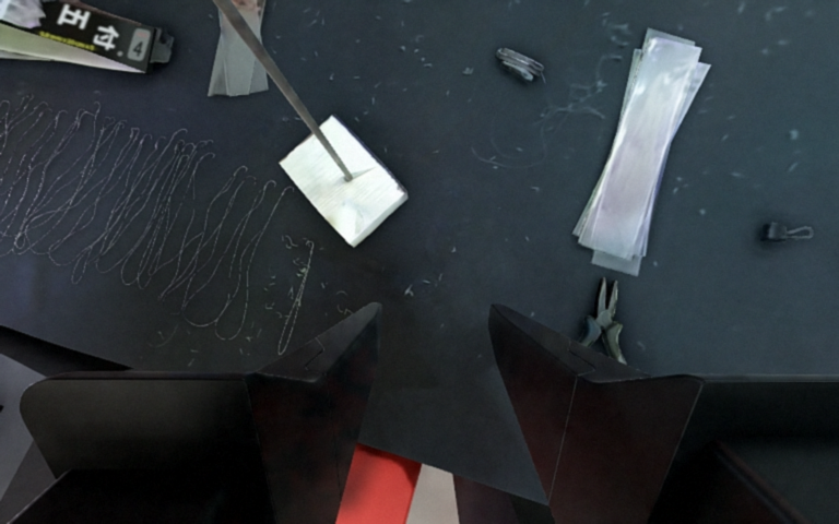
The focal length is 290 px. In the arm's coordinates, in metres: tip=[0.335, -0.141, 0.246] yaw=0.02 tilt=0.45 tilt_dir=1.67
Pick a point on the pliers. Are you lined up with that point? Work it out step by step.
Pliers: at (592, 331)
Where the gripper would land: (431, 305)
Offset right in the picture: about 0.135 m
Offset up in the picture: about -0.020 m
Picture right, in the arm's axes = (cos(yaw), sin(yaw)) = (cos(0.02), sin(0.02)) = (1.000, 0.020)
Picture up, in the arm's axes = (-sin(yaw), cos(yaw)) = (-0.020, 1.000)
Move = offset right * picture right + offset up * picture up = 0.135 * (1.000, 0.020) + (-0.020) * (-0.020, 1.000) = (0.135, -0.017) m
Goal = tip + move = (0.335, -0.141) + (0.135, -0.017) = (0.470, -0.158) m
Distance to move = sqrt(0.135^2 + (-0.017)^2) = 0.136 m
Lined up (within 0.02 m)? 0.136 >= 0.02, so no
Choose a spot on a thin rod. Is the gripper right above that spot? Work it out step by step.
Thin rod: at (262, 57)
Where the gripper would land: (431, 305)
Offset right in the picture: about -0.069 m
Offset up in the picture: about 0.104 m
Picture right, in the arm's axes = (cos(yaw), sin(yaw)) = (cos(0.02), sin(0.02)) = (1.000, 0.020)
Picture up, in the arm's axes = (-sin(yaw), cos(yaw)) = (-0.020, 1.000)
Move = offset right * picture right + offset up * picture up = -0.069 * (1.000, 0.020) + 0.104 * (-0.020, 1.000) = (-0.071, 0.103) m
Goal = tip + move = (0.335, -0.141) + (-0.071, 0.103) = (0.264, -0.038) m
Distance to move = sqrt((-0.071)^2 + 0.103^2) = 0.125 m
Lined up (within 0.02 m)? 0.125 >= 0.02, so no
